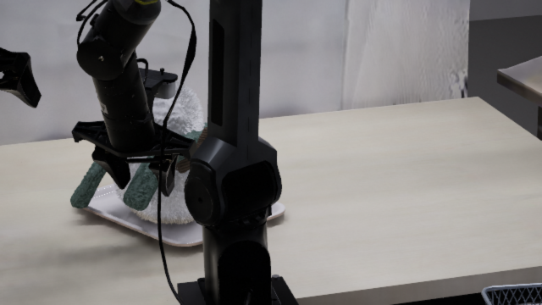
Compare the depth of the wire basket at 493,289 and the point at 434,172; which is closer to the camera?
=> wire basket at 493,289
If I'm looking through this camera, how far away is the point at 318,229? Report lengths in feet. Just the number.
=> 6.0
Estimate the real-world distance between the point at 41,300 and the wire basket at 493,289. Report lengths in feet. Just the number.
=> 1.8
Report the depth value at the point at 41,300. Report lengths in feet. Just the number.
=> 5.4
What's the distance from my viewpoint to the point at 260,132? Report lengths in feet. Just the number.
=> 7.4
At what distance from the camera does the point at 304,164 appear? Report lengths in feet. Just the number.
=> 6.9
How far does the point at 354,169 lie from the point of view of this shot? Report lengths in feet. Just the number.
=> 6.8
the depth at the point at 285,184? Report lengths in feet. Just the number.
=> 6.6
